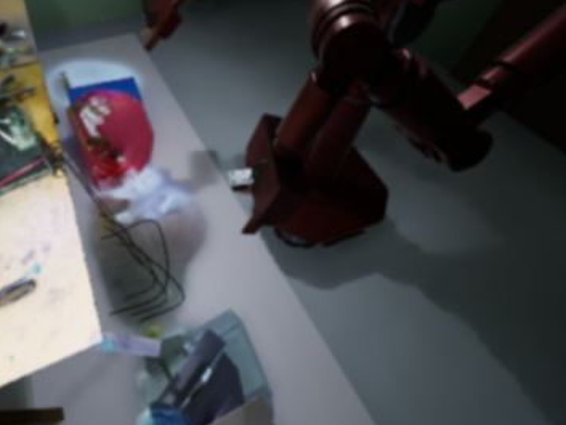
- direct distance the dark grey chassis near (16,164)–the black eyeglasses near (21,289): 31 cm
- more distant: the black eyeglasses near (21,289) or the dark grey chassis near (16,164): the dark grey chassis
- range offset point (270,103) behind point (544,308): 42 cm
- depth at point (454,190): 185 cm
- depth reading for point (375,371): 126 cm
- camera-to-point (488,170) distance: 198 cm
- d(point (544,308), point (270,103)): 172 cm
